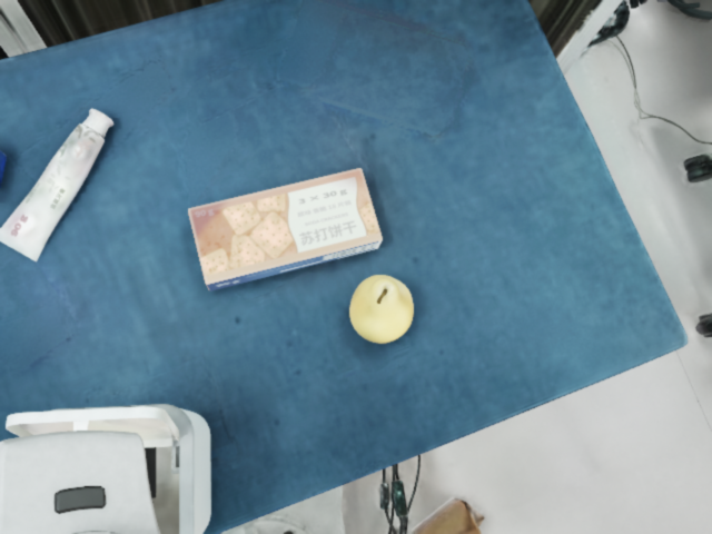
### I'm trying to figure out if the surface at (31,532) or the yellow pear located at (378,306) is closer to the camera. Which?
The surface at (31,532) is closer to the camera.

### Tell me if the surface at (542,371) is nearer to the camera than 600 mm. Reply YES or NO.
NO

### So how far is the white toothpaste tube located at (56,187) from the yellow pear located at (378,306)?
They're about 385 mm apart.

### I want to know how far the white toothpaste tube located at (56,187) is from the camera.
Looks like 761 mm.

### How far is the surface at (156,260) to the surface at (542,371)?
Just about 460 mm.

